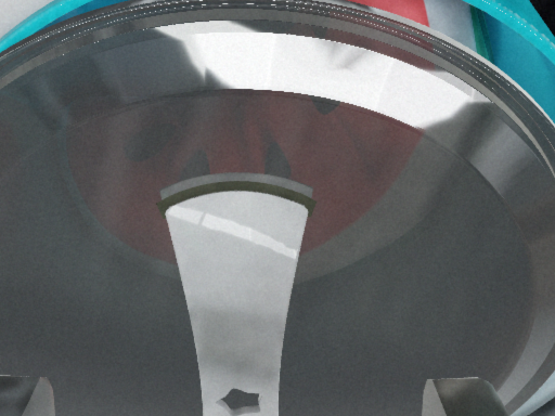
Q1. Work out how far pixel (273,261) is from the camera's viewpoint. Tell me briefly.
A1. 0.11 m, roughly.

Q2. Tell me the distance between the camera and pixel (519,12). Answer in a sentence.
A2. Pixel (519,12) sits about 0.10 m away.

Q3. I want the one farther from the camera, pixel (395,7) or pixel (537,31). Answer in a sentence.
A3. The farther one is pixel (395,7).

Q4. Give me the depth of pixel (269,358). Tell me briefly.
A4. Approximately 0.11 m.

